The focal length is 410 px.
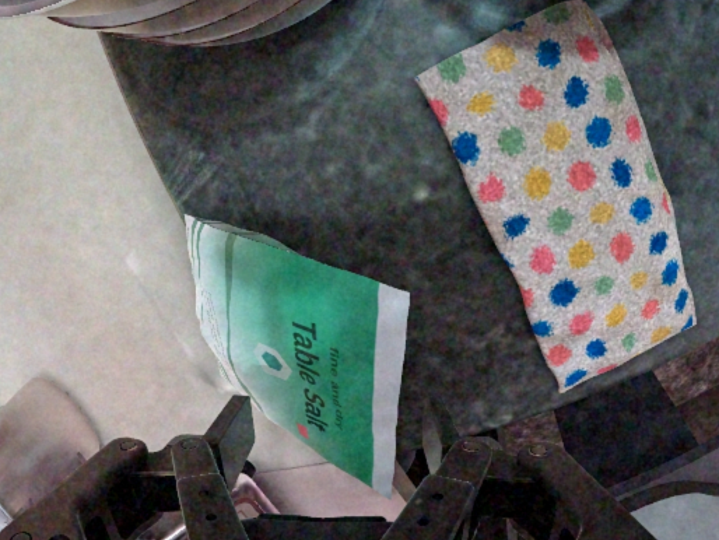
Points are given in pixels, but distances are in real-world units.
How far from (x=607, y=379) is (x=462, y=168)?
0.164 m

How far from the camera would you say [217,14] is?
10.5 centimetres

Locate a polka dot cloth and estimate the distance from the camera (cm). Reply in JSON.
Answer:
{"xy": [572, 267], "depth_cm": 18.8}

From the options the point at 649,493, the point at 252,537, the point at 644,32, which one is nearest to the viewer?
the point at 252,537

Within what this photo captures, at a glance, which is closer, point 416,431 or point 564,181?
point 564,181

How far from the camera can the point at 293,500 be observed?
322 mm

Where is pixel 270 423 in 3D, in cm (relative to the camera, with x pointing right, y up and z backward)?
(-6.7, -11.5, -28.5)

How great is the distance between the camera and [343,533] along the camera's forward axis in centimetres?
7.5

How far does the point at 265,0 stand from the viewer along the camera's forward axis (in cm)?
10.6

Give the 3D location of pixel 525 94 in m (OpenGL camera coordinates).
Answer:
(0.075, 0.080, -0.163)

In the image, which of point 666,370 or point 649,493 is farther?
point 666,370

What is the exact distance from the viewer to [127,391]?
0.311m

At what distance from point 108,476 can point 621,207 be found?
0.768ft

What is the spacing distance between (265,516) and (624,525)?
0.080 m

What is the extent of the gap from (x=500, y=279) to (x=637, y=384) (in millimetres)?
324

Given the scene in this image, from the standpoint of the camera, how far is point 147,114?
20.9 centimetres

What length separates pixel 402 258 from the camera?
214 millimetres

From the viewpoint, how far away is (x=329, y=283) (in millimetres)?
148
